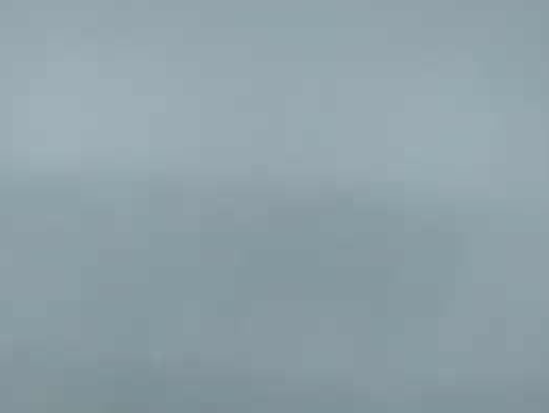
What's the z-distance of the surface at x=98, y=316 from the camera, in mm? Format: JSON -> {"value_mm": 205}
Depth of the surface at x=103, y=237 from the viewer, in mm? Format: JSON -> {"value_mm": 204}
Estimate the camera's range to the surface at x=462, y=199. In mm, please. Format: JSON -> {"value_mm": 213}
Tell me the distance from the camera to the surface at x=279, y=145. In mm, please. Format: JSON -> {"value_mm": 207}
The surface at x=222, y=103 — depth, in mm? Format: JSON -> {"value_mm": 205}
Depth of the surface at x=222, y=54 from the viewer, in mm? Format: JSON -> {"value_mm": 204}
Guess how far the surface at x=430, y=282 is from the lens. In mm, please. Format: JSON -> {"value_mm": 214}
